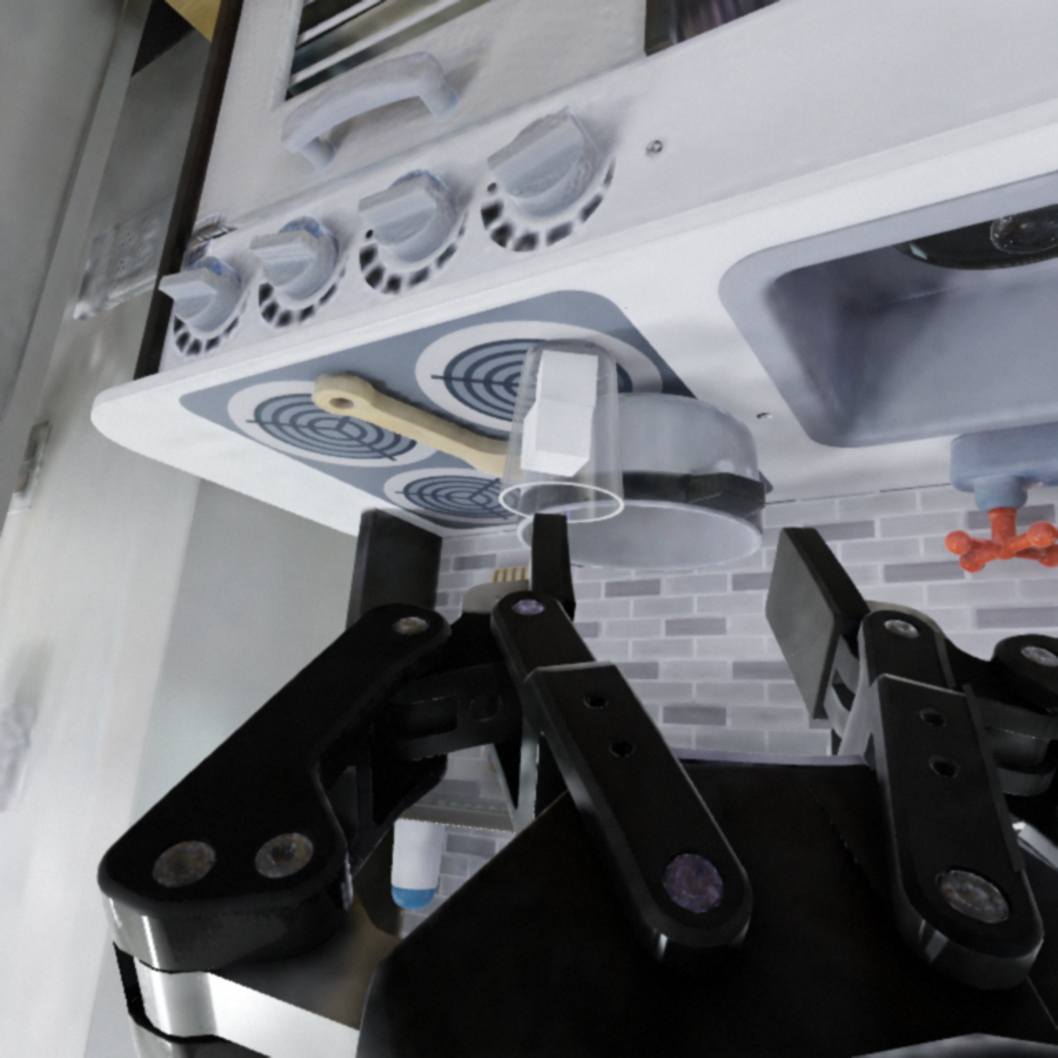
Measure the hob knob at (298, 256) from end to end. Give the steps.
Actual size ≈ 4.1 cm
Edge pixels: (264, 276), (335, 237)
Apparent size = √((335 - 264)² + (276 - 237)²) = 81 px
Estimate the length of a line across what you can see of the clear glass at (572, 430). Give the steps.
Actual size ≈ 4.5 cm
Edge pixels: (511, 430), (619, 430)
Apparent size = 619 - 511 = 108 px
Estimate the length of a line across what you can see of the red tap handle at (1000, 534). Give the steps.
Actual size ≈ 2.6 cm
Edge pixels: (999, 507), (1002, 559)
Apparent size = √((1002 - 999)² + (559 - 507)²) = 52 px
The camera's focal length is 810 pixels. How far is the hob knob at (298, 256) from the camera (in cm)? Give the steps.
Distance from the camera = focal length · actual size / apparent size = 810 · 4.1 / 81 = 41.0 cm
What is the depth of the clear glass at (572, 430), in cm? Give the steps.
Distance from the camera = focal length · actual size / apparent size = 810 · 4.5 / 108 = 33.8 cm
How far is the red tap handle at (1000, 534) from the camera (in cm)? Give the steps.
Distance from the camera = focal length · actual size / apparent size = 810 · 2.6 / 52 = 40.5 cm
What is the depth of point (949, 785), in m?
0.09
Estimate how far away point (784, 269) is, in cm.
28.4
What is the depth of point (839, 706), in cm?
13.2
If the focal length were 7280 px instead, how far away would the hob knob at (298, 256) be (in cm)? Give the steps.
Distance from the camera = focal length · actual size / apparent size = 7280 · 4.1 / 81 = 368.5 cm
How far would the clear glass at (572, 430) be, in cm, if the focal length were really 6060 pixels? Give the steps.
Distance from the camera = focal length · actual size / apparent size = 6060 · 4.5 / 108 = 252.5 cm
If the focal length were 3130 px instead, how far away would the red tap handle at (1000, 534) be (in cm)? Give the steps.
Distance from the camera = focal length · actual size / apparent size = 3130 · 2.6 / 52 = 156.5 cm
